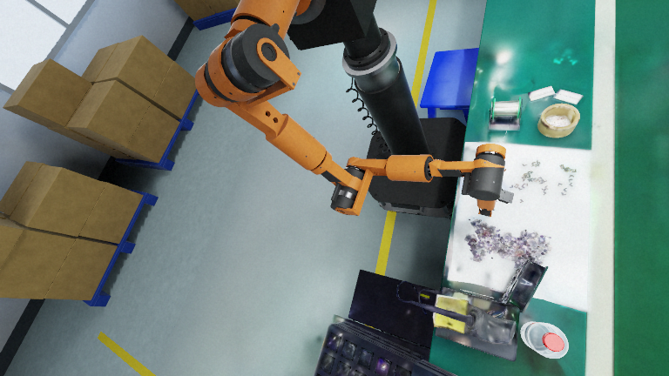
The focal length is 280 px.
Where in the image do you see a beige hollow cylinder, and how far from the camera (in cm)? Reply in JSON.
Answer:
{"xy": [557, 119], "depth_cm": 86.5}

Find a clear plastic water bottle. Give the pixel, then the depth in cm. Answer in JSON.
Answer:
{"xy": [539, 329], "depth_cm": 55.8}

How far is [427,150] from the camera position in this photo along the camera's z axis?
123.8 centimetres

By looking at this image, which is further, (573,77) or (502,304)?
(573,77)

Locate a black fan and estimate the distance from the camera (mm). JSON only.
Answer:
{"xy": [521, 299], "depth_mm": 651}

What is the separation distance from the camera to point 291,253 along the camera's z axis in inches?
76.32

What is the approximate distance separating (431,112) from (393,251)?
803 mm

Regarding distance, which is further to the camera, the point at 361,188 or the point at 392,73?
the point at 392,73

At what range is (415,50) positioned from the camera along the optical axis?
2146 mm

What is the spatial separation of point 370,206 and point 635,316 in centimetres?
126.9

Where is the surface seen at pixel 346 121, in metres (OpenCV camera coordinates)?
(0.092, -0.520, 2.182)

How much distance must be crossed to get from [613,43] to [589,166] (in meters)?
0.439

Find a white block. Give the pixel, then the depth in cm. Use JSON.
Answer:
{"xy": [549, 90], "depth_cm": 90.6}

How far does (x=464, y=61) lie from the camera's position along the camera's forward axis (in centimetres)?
140.1

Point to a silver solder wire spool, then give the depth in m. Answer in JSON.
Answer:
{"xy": [500, 117], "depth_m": 0.946}

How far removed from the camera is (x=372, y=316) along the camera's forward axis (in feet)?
3.850

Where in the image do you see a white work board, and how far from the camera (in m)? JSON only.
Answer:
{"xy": [571, 278], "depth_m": 0.710}

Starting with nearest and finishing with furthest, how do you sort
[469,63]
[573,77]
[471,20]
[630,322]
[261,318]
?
1. [630,322]
2. [573,77]
3. [469,63]
4. [261,318]
5. [471,20]

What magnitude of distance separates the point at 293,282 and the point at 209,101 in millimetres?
1574

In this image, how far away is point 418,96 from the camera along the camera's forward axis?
1976 mm

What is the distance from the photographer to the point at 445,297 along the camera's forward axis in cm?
72.1

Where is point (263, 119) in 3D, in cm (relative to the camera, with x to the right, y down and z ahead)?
(-13.0, -12.5, 51.3)

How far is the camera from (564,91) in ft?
2.902
